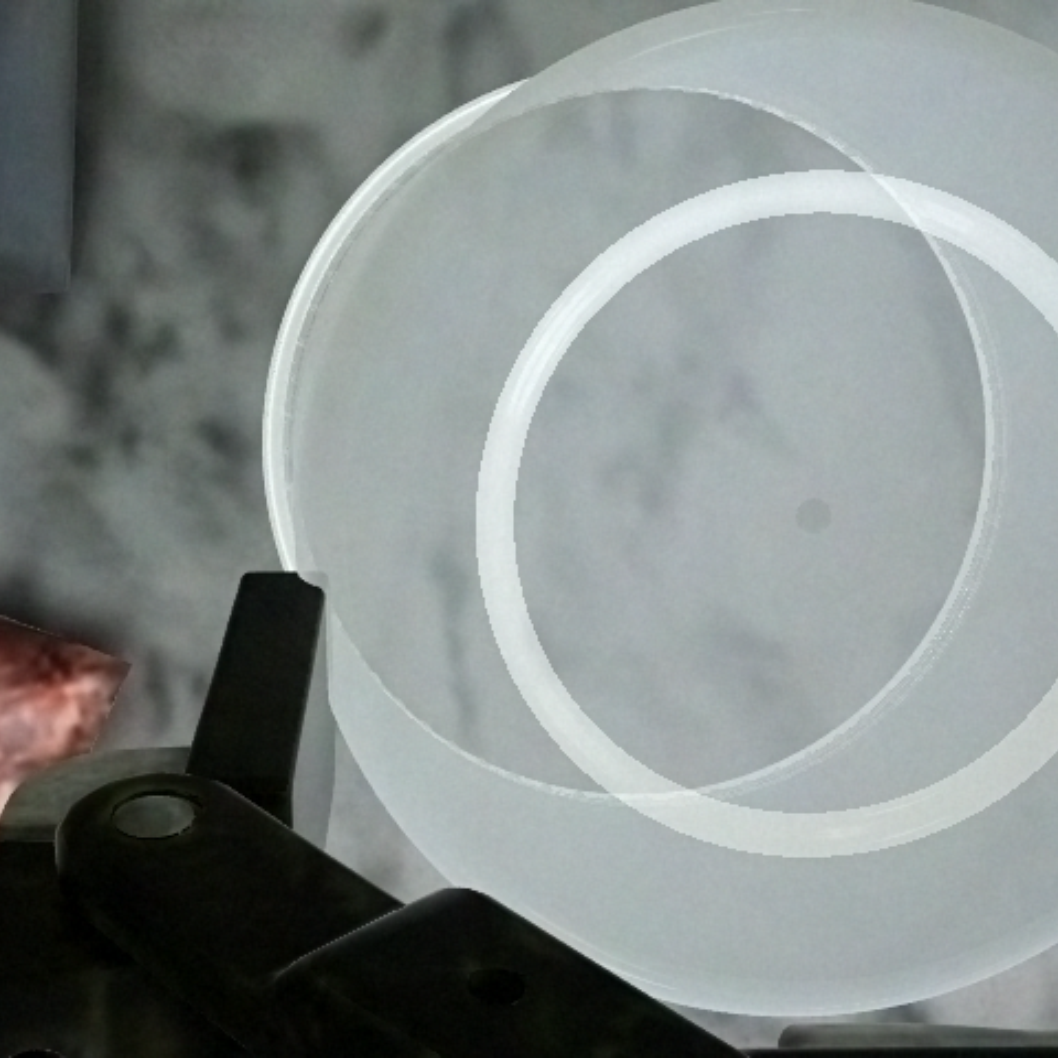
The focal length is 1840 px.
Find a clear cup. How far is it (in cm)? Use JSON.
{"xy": [657, 505], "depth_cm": 15.3}
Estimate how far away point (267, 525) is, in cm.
28.5
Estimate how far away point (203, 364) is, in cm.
28.2
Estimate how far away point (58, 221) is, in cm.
26.6
